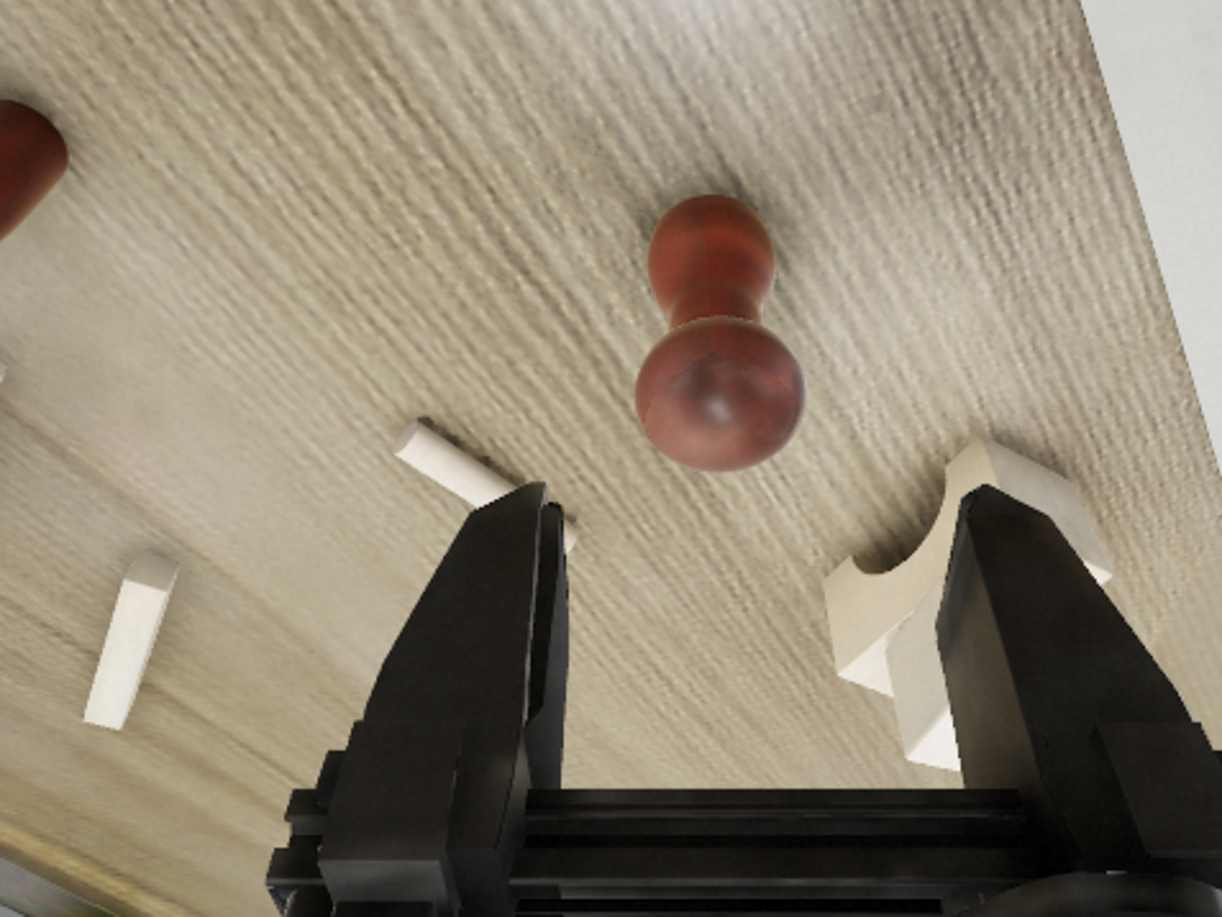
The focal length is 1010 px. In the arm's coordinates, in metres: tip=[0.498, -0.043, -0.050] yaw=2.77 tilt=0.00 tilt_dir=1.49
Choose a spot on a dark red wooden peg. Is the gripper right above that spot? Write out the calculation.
Dark red wooden peg: at (744, 418)
Going straight down, the gripper lands at: (742, 425)
Offset right in the picture ≈ 0.001 m
Offset up in the picture ≈ 0.001 m
Picture right, in the arm's axes = (cos(yaw), sin(yaw)) = (cos(2.77), sin(2.77)) = (-0.932, 0.363)
Picture up, in the arm's axes = (-sin(yaw), cos(yaw)) = (-0.363, -0.932)
Move = offset right × picture right + offset up × picture up = 0.001 × (-0.932, 0.363) + 0.001 × (-0.363, -0.932) = (-0.001, -0.001) m
New position = tip + move = (0.498, -0.043) + (-0.001, -0.001) = (0.497, -0.044) m
Length of the move = √((-0.001)² + (-0.001)²) = 0.001 m
Lined up (within 0.02 m)? 0.001 < 0.02, so yes
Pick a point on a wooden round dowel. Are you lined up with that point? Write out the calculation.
Wooden round dowel: at (485, 480)
Going straight down, the gripper lands at: (742, 425)
Offset right in the picture ≈ -0.053 m
Offset up in the picture ≈ -0.059 m
Picture right, in the arm's axes = (cos(yaw), sin(yaw)) = (cos(2.77), sin(2.77)) = (-0.932, 0.363)
Picture up, in the arm's axes = (-sin(yaw), cos(yaw)) = (-0.363, -0.932)
Move = offset right × picture right + offset up × picture up = -0.053 × (-0.932, 0.363) + (-0.059) × (-0.363, -0.932) = (0.071, 0.036) m
New position = tip + move = (0.498, -0.043) + (0.071, 0.036) = (0.569, -0.007) m
Length of the move = √(0.071² + 0.036²) = 0.080 m
Lined up (within 0.02 m)? 0.080 ≥ 0.02, so no
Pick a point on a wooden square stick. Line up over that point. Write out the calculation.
Wooden square stick: at (114, 677)
Going straight down, the gripper lands at: (742, 425)
Offset right in the picture ≈ -0.161 m
Offset up in the picture ≈ -0.130 m
Picture right, in the arm's axes = (cos(yaw), sin(yaw)) = (cos(2.77), sin(2.77)) = (-0.932, 0.363)
Picture up, in the arm's axes = (-sin(yaw), cos(yaw)) = (-0.363, -0.932)
Move = offset right × picture right + offset up × picture up = -0.161 × (-0.932, 0.363) + (-0.130) × (-0.363, -0.932) = (0.197, 0.063) m
New position = tip + move = (0.498, -0.043) + (0.197, 0.063) = (0.695, 0.020) m
Length of the move = √(0.197² + 0.063²) = 0.207 m
Lined up before the move (within 0.02 m)? 0.207 ≥ 0.02, so no
